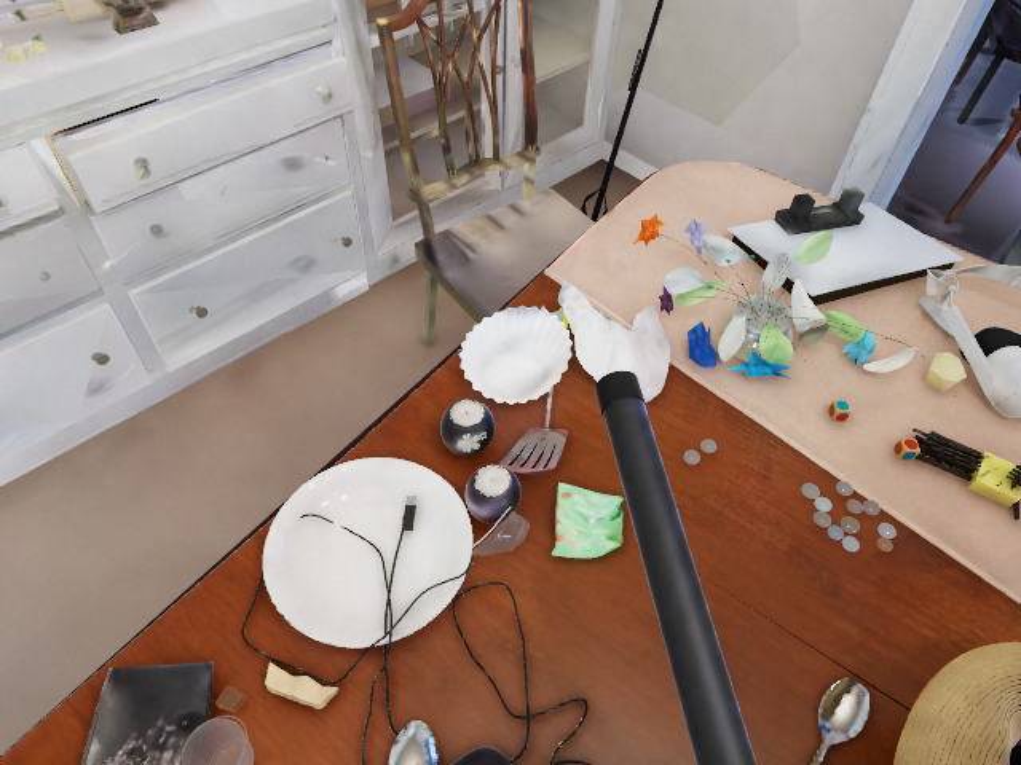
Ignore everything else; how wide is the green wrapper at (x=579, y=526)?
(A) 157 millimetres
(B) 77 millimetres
B
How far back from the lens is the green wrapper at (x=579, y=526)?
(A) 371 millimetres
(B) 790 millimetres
B
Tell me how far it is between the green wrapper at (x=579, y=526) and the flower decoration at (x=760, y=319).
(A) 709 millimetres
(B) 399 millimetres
B
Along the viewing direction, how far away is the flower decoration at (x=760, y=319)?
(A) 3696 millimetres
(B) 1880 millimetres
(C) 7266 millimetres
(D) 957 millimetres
D
